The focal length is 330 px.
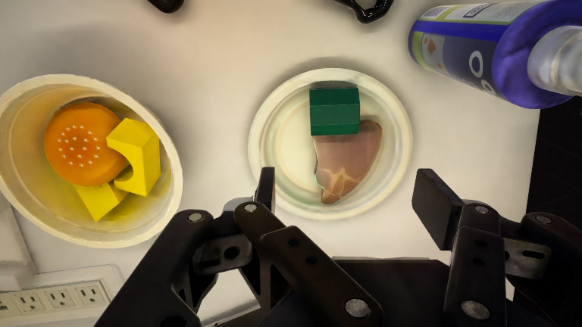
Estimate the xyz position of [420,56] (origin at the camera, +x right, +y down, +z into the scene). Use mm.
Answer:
(101, -83, 258)

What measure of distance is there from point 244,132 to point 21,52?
0.660ft

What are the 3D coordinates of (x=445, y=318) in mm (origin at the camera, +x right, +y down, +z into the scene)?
(34, 34, 73)

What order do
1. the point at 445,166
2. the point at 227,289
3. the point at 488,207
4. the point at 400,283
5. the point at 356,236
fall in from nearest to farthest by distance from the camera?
the point at 400,283 < the point at 488,207 < the point at 445,166 < the point at 356,236 < the point at 227,289

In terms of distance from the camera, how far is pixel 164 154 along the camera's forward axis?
0.32m

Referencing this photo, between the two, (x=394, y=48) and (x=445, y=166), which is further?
(x=445, y=166)

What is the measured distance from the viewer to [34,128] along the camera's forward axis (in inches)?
11.16

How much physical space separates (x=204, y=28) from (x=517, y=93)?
231mm

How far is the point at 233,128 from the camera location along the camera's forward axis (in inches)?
12.41

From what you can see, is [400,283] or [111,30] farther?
[111,30]

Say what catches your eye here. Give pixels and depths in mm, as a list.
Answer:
- toy bun (86, 128): 278 mm
- green toy block (331, 115): 266 mm
- toy steak (354, 154): 311 mm
- yellow arch block (128, 142): 265 mm

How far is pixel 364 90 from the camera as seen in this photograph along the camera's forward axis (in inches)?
11.26

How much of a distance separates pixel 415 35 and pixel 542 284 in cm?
20.5

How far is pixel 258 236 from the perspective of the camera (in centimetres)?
10.2

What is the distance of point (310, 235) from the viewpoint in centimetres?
36.7

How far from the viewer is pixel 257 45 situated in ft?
0.93

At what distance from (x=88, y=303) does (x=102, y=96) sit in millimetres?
265

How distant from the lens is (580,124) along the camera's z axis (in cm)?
109.8
